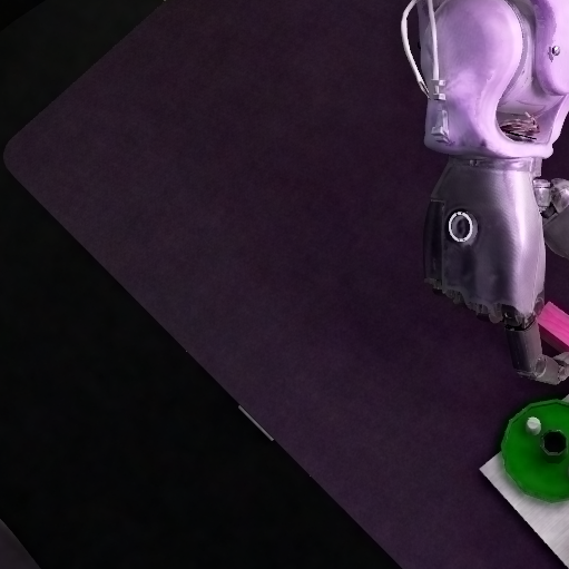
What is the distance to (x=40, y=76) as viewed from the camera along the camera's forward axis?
2071 mm

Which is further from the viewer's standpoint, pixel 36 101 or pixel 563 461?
pixel 36 101

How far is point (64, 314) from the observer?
1908mm

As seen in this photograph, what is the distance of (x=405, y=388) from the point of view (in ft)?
3.343

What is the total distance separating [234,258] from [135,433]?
78.3 centimetres

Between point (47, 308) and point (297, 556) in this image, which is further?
point (47, 308)

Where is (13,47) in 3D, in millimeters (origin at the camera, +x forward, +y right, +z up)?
(2101, -432, 379)

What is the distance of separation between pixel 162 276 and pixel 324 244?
13.8 centimetres

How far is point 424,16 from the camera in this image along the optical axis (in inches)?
35.15

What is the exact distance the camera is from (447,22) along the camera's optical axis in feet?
2.804

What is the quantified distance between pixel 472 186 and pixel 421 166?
0.693ft

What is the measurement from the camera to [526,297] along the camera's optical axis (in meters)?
0.875

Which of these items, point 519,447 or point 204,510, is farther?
point 204,510

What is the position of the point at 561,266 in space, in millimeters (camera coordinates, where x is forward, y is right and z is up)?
(1033, 215, 14)

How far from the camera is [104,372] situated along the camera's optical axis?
1.863m

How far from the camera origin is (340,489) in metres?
0.998

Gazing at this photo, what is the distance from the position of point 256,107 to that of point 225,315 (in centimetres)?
19.3

